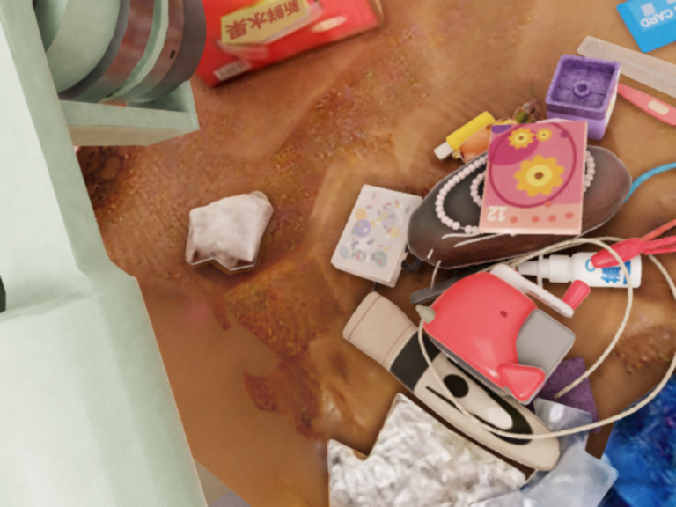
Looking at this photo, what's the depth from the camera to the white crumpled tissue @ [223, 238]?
About 23.7 inches.

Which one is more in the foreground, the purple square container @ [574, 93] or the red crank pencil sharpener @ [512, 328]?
The red crank pencil sharpener.

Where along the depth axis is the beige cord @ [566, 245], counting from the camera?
About 19.8 inches.

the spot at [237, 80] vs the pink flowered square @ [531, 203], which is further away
The spot at [237, 80].

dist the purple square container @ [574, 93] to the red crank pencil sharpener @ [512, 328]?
About 8.1 inches.

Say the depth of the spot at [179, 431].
About 7.7 inches.

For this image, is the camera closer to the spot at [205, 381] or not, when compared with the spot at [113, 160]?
Yep.

